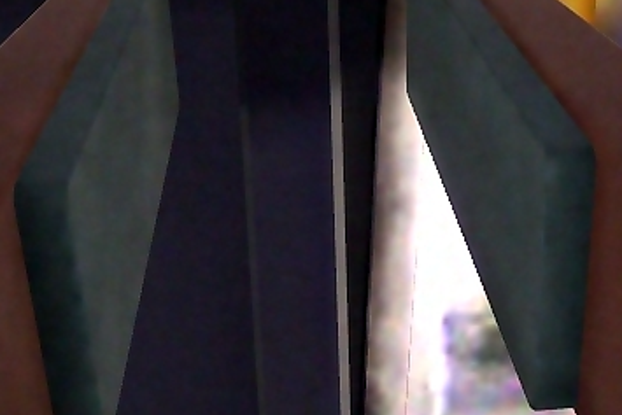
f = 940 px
Move the jaws to point at point (x=480, y=354): how far each way? (Unit: cm) Right: 2.8 cm, down: 5.5 cm
how far forward must the claw go to be level with point (x=480, y=354)
(Unit: cm) 0.9 cm
